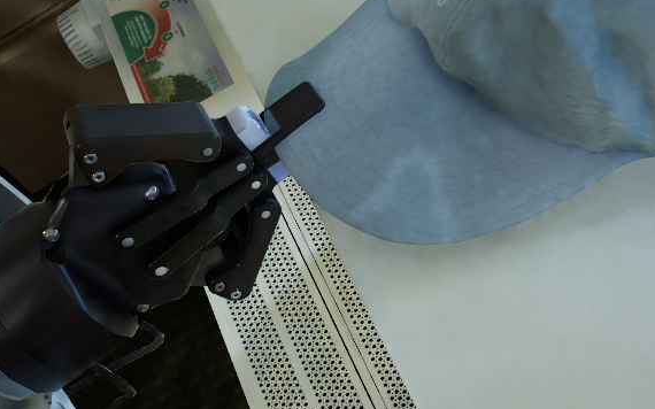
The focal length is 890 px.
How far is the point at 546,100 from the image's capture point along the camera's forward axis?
0.341 m

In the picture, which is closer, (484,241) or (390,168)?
(390,168)

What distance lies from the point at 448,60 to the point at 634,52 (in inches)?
2.83

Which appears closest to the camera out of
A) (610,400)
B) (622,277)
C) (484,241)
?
(610,400)

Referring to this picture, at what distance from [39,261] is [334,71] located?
148 millimetres

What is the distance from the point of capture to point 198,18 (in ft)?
2.617

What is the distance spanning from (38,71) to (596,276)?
1.138 m

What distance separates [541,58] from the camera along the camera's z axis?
1.078 ft

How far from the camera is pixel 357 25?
40.4 cm

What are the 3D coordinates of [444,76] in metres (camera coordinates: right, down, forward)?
(0.049, -0.054, 0.372)

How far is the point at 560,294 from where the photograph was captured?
0.373 m

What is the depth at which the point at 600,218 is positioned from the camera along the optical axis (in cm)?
38.5

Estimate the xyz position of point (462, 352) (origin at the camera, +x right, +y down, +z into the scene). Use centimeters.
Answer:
(5.7, 6.2, 37.4)

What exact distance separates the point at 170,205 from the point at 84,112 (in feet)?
0.168

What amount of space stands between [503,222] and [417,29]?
0.090 m

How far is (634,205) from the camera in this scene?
38.3 cm

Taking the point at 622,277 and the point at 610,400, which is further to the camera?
the point at 622,277

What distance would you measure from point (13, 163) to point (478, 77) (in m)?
1.233

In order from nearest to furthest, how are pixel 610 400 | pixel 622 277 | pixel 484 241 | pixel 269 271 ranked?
1. pixel 610 400
2. pixel 622 277
3. pixel 484 241
4. pixel 269 271

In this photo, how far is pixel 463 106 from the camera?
1.204 feet

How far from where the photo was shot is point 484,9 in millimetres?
328

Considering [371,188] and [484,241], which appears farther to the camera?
[484,241]

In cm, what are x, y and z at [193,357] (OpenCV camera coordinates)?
(-20.1, 23.1, 134.2)
